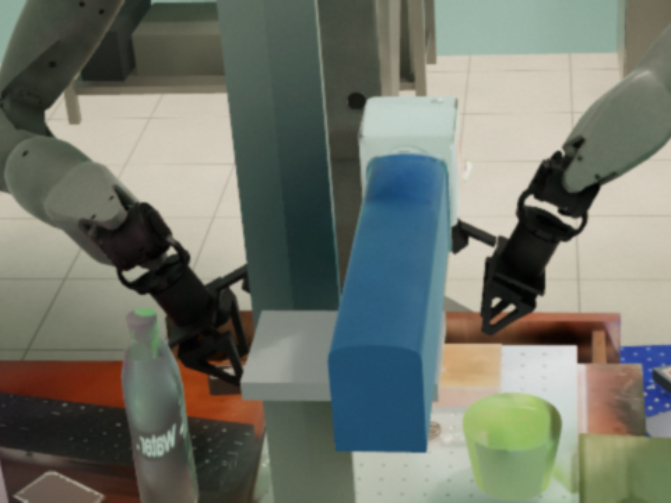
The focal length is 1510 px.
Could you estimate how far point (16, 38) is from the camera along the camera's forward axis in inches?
81.20

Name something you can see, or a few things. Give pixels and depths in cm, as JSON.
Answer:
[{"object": "green plastic container", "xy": [515, 470], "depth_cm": 157.0}, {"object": "clear plastic bottle", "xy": [155, 449], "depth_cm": 159.8}]

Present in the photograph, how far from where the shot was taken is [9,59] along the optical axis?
207.6cm

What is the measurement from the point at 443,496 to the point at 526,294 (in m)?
0.346

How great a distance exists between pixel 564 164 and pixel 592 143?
1.63 inches

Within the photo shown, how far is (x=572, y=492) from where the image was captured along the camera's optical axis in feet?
5.269

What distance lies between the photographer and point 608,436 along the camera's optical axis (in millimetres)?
1650

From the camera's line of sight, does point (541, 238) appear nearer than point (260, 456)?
No

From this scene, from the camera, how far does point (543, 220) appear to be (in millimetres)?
1863

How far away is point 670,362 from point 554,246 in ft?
2.084

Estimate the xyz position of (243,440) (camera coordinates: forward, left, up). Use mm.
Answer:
(1744, 105, -218)

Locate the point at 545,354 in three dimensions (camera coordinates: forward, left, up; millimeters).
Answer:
(1836, -256, -125)

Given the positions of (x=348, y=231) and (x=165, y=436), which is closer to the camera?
(x=165, y=436)

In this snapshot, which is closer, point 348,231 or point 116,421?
point 116,421

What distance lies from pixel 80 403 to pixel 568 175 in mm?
646

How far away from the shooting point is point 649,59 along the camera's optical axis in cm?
183.2

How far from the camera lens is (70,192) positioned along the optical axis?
183.7 cm

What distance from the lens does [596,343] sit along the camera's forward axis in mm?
1946
